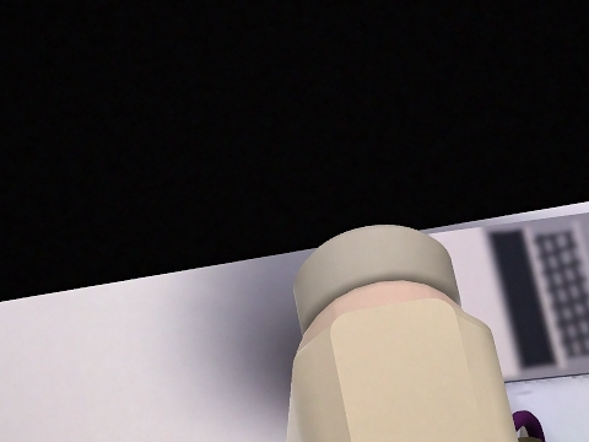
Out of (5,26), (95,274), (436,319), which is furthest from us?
(5,26)

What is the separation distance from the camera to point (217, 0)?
9.141 feet

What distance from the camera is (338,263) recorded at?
1.351 m

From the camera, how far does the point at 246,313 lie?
1.634 meters

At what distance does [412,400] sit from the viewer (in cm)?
128.1

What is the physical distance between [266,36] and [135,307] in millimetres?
1135

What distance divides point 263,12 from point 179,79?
0.115m

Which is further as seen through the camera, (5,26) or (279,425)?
(5,26)

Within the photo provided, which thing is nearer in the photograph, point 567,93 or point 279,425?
point 279,425

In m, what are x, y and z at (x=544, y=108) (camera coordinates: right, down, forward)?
(0.238, -0.107, 2.668)

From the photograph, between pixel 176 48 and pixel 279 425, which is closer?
pixel 279 425

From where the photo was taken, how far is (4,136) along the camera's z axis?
8.861 ft

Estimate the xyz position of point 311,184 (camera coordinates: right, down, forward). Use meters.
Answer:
(0.016, -0.034, 2.635)

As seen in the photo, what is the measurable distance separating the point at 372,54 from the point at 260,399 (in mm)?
1165

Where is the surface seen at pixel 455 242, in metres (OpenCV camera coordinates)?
(0.095, 0.013, 1.650)

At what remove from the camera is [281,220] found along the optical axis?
2.612 metres

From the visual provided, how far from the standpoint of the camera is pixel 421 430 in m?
1.271

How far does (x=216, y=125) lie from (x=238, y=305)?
3.477 feet

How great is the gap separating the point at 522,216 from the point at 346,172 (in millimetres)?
984

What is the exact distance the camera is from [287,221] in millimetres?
2610

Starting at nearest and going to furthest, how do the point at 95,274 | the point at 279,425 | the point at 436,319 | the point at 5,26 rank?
1. the point at 436,319
2. the point at 279,425
3. the point at 95,274
4. the point at 5,26

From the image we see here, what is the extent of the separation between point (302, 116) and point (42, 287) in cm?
30.8

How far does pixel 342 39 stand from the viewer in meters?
2.741
